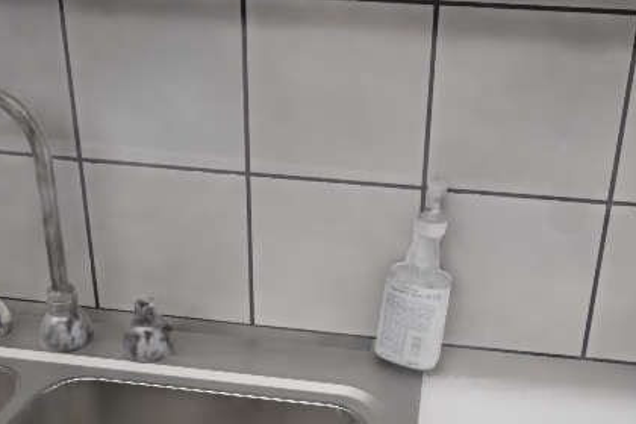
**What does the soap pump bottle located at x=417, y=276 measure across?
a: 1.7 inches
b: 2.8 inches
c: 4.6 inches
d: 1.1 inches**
b: 2.8 inches

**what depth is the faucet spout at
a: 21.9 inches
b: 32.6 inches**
b: 32.6 inches

